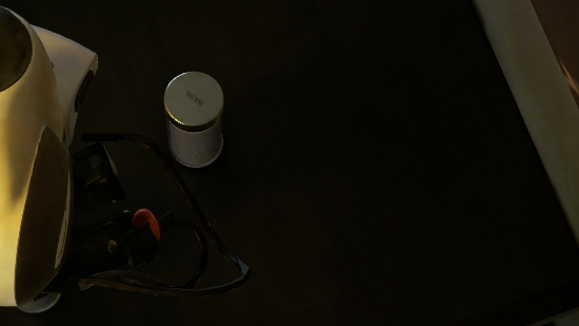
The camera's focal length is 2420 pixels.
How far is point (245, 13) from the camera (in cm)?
194.3
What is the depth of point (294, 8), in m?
1.944
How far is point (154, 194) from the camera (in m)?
1.891
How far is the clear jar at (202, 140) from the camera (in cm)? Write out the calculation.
Real span ~ 4.3 cm
Edges: (168, 143), (224, 139)
Apparent span = sqrt((224 - 168)**2 + (143 - 139)**2) = 56 px
Distance from the camera = focal length * real span / apparent span = 2420 * 4.3 / 56 = 185.8 cm
